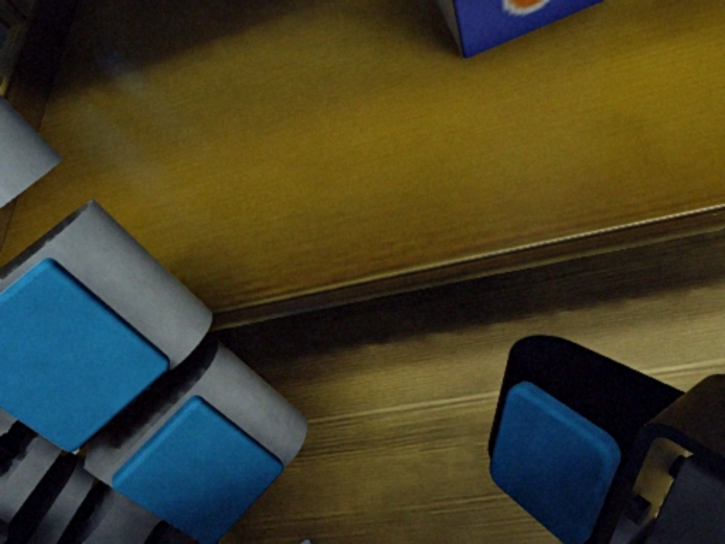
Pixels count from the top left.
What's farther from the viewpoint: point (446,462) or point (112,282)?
Point (446,462).

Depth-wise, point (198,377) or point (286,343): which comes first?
That would be point (198,377).

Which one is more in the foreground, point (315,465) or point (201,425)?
point (201,425)

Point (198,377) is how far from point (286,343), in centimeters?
19.3 cm

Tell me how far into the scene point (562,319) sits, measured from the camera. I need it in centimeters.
The camera is 23.6 cm from point (562,319).

